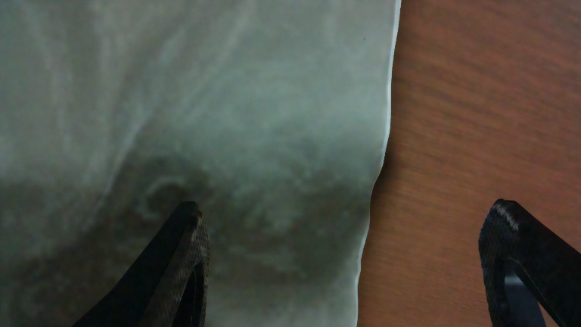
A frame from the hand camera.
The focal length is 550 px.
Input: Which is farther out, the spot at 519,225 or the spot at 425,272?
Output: When the spot at 519,225 and the spot at 425,272 are compared by camera distance, the farther is the spot at 425,272.
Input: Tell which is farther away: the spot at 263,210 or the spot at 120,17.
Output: Of the spot at 263,210 and the spot at 120,17, the one sitting further away is the spot at 263,210.
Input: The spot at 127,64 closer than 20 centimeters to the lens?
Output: yes
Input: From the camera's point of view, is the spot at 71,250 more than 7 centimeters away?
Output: yes
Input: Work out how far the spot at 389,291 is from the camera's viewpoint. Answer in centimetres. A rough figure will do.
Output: The spot at 389,291 is at a depth of 20 centimeters.
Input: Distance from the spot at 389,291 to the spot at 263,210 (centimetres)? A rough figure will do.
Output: The spot at 263,210 and the spot at 389,291 sit about 7 centimeters from each other.
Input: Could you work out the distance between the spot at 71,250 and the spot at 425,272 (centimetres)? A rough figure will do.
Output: Measured point to point, the spot at 71,250 and the spot at 425,272 are 12 centimeters apart.
